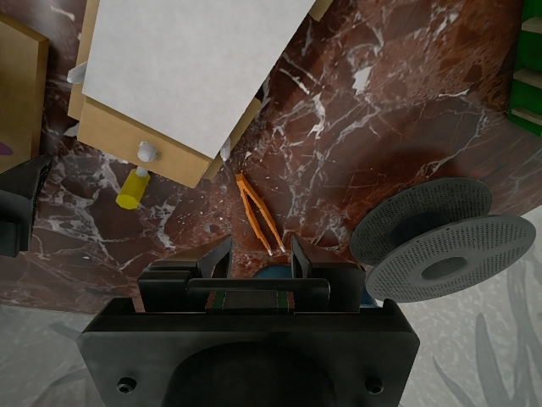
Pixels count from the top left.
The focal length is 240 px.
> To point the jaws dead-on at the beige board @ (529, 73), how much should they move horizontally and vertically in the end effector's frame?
Right: 214 millimetres and up: 116 millimetres.
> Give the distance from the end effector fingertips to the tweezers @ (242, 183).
85 millimetres.
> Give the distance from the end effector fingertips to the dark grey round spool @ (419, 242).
186 millimetres.
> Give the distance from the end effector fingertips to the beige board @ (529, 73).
252 millimetres.
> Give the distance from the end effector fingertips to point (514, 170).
332 millimetres.
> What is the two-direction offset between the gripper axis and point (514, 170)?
Right: 304 millimetres and up: 19 millimetres.
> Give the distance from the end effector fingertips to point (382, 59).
172 millimetres.
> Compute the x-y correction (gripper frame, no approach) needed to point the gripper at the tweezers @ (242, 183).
Left: 22 millimetres and up: 19 millimetres.
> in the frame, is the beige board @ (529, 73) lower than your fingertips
No.
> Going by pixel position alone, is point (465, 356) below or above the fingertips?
Below.
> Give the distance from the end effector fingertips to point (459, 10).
220 millimetres.
